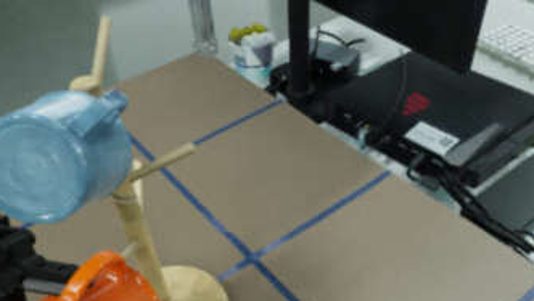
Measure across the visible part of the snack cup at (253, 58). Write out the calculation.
Real size ≈ 7.6 cm
Endpoints: (235, 62), (273, 55)
Apparent size = sqrt((273 - 235)^2 + (62 - 55)^2) = 39 px
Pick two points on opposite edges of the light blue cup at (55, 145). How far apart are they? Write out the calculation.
Real size ≈ 6.8 cm
Endpoints: (34, 101), (85, 206)
Apparent size = sqrt((85 - 34)^2 + (206 - 101)^2) = 117 px
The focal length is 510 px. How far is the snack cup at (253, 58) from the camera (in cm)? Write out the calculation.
Distance from the camera = focal length * real size / apparent size = 510 * 7.6 / 39 = 99.4 cm
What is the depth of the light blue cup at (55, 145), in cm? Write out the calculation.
Distance from the camera = focal length * real size / apparent size = 510 * 6.8 / 117 = 29.6 cm
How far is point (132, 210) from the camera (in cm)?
42.3
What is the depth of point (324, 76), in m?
1.02
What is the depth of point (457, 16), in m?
0.71
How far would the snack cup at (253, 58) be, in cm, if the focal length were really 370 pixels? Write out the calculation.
Distance from the camera = focal length * real size / apparent size = 370 * 7.6 / 39 = 72.1 cm
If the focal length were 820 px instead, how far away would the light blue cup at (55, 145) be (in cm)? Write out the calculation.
Distance from the camera = focal length * real size / apparent size = 820 * 6.8 / 117 = 47.7 cm
